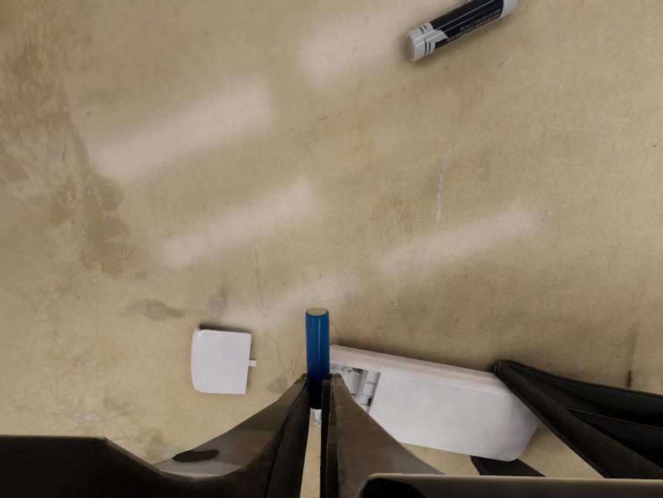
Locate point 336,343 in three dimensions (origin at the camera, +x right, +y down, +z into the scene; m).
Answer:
(0.004, 0.060, 0.157)

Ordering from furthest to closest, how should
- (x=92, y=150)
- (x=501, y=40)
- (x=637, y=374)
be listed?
(x=637, y=374), (x=92, y=150), (x=501, y=40)

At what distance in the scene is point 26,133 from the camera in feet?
0.424

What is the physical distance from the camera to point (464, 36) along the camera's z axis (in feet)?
0.357

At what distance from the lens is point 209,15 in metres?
0.111

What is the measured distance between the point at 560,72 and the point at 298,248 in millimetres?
148

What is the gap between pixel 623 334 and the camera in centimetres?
14.7

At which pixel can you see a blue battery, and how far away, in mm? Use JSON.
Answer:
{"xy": [316, 359], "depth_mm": 105}

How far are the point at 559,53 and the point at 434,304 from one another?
5.16 inches

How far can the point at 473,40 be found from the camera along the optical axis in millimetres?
109

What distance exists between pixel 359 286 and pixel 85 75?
17.0 centimetres

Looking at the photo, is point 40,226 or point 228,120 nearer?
point 228,120

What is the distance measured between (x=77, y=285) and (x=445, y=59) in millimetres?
235

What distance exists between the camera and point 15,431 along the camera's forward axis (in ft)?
0.631

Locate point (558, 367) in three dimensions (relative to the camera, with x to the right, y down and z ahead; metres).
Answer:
(0.144, 0.075, 0.155)

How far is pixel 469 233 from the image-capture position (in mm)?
133

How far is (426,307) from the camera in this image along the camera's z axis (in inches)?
5.80

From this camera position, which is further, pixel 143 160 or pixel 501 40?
pixel 143 160
